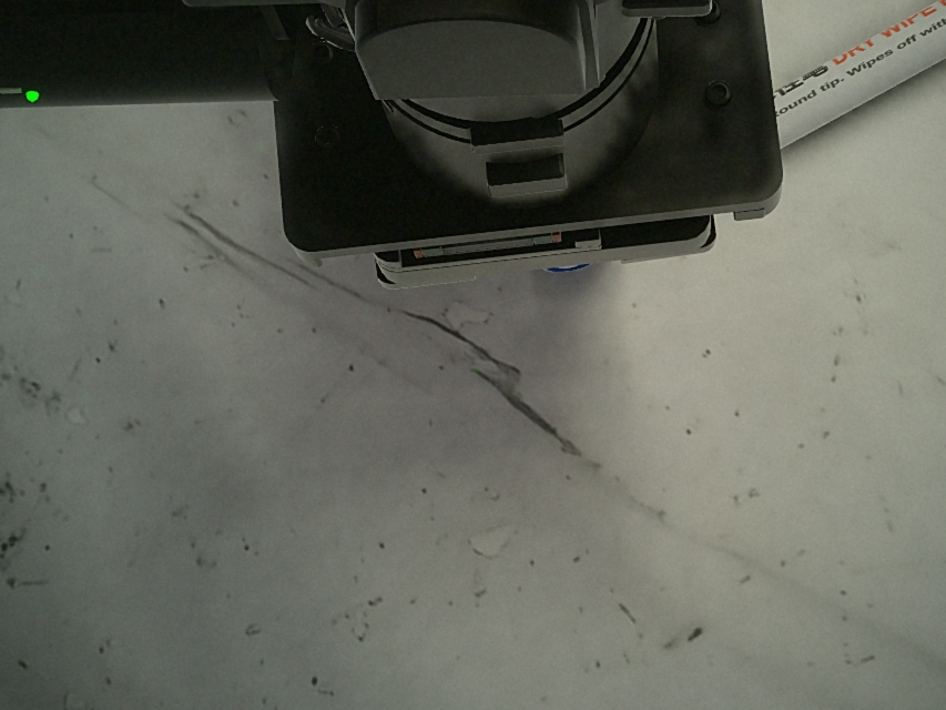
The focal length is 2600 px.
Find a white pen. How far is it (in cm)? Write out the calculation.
Position in the image: (899, 52)
Edge pixels: (889, 27), (914, 74)
Span in pixels = √((914 − 889)² + (74 − 27)²) = 53 px
Actual span ≈ 1.3 cm
Distance = focal length × actual span / span in pixels = 2600 × 1.3 / 53 = 63.8 cm
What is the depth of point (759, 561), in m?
0.616
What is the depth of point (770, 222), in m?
0.632
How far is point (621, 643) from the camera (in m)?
0.614
